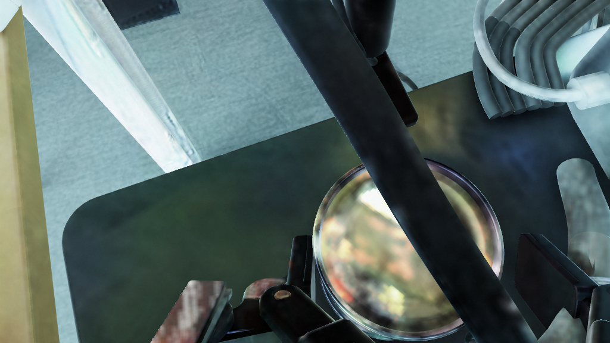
Say how far the tool tip is from point column 47, row 289. Give it in inches. Answer: 7.9 inches
Say how far the tool tip is from point column 498, row 131. Give it in inches. Answer: 3.3 inches
Say how far the tool tip is from point column 457, row 120. Give it in inches. Answer: 3.1 inches
